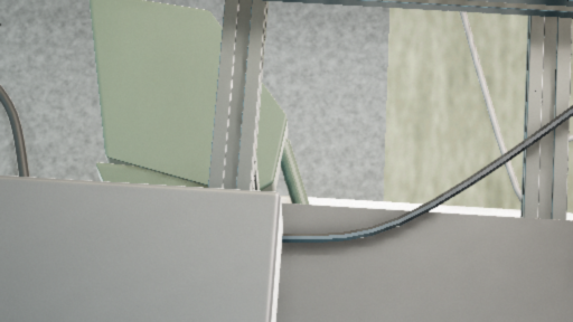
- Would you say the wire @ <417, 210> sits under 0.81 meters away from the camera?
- no
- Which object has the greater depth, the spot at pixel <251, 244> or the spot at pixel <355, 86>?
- My answer is the spot at pixel <355, 86>.
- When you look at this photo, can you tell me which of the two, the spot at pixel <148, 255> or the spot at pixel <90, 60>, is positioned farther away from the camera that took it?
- It would be the spot at pixel <90, 60>.
